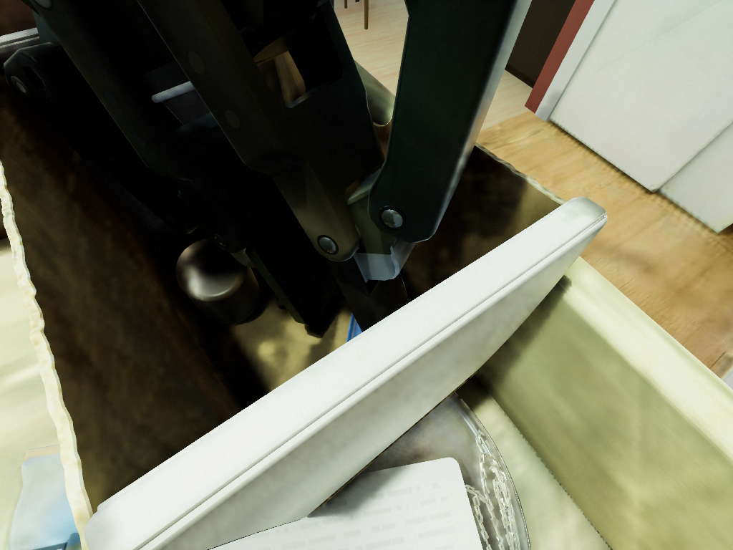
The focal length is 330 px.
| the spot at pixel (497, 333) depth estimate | 7.1cm |
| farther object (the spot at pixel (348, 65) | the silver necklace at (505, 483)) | The silver necklace at (505, 483) |
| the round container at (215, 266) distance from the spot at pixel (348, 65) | 8.7cm |
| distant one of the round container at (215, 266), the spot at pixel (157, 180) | The round container at (215, 266) |
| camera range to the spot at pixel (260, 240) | 9.8cm |
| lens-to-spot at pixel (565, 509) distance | 11.4cm |
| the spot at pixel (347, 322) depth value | 13.6cm |
